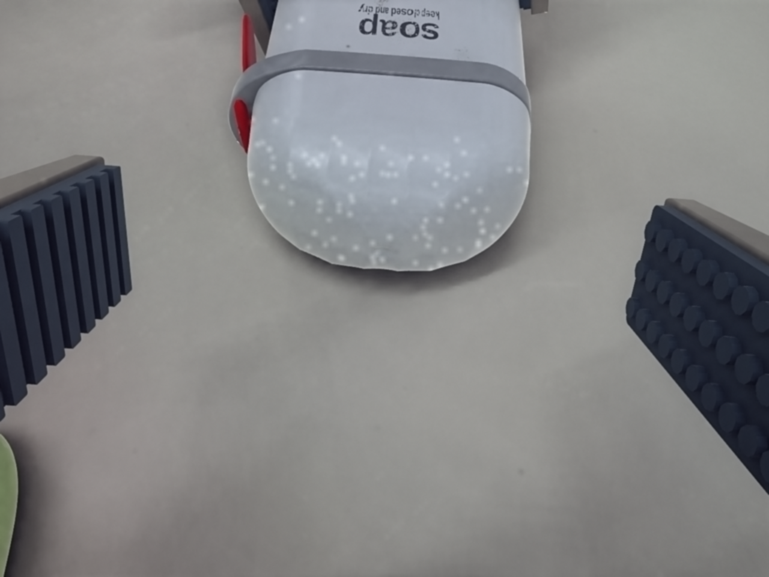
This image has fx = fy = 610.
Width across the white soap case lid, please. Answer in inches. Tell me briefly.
roughly 1.7 inches
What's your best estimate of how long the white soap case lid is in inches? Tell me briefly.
Estimated 2.4 inches.
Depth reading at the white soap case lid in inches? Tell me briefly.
Its depth is about 4.9 inches.
